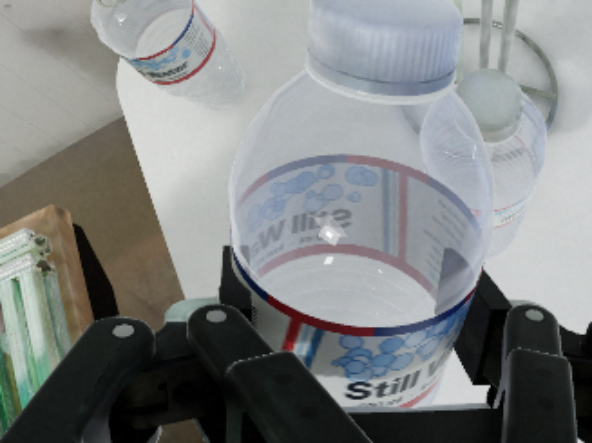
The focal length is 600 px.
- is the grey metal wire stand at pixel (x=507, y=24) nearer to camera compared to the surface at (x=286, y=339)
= No
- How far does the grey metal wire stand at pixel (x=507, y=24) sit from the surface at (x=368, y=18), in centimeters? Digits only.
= 17.8
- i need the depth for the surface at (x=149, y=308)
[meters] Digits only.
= 1.257
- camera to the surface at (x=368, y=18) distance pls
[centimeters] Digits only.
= 10.2
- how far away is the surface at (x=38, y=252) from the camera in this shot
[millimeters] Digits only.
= 471
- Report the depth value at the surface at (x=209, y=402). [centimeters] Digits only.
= 11.6
